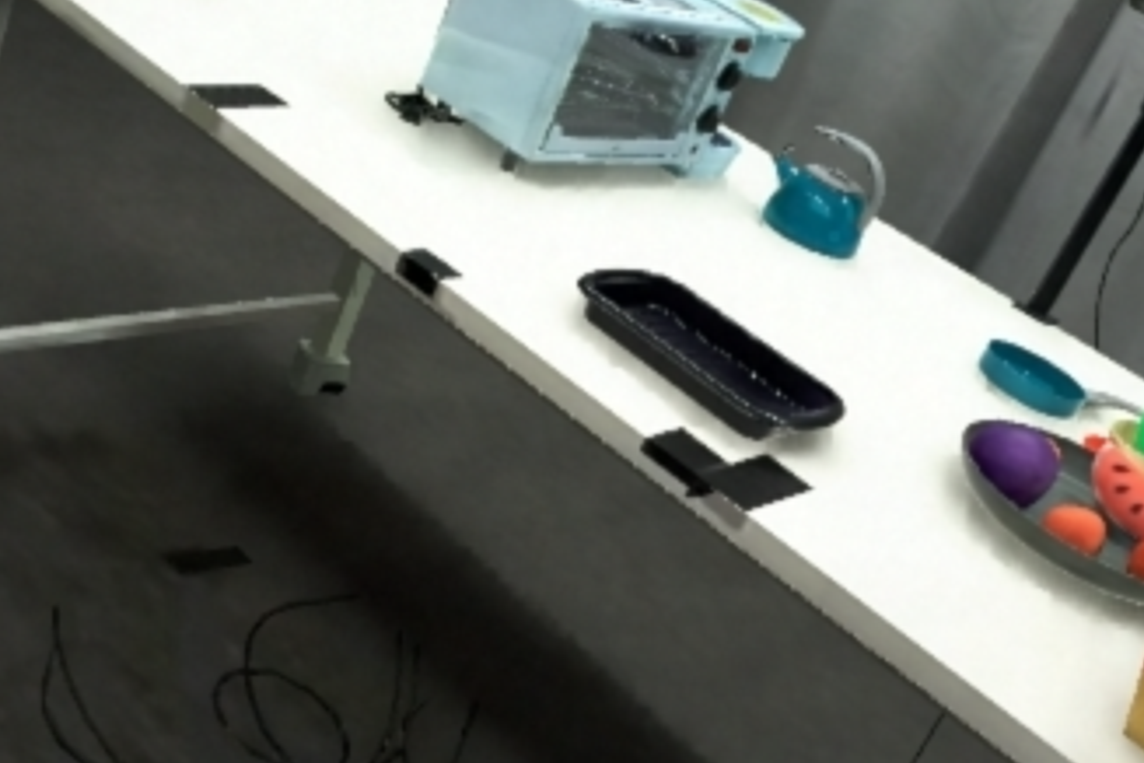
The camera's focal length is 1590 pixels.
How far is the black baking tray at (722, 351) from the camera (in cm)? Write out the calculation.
True size ≈ 24.5 cm
Edges: (591, 272), (811, 430)
Size in the image = √((811 − 591)² + (430 − 272)²) = 271 px
Distance = focal length × true size ÷ size in the image = 1590 × 24.5 ÷ 271 = 143.7 cm
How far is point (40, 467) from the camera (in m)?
2.215
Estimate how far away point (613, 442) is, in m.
1.260
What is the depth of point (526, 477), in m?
2.720
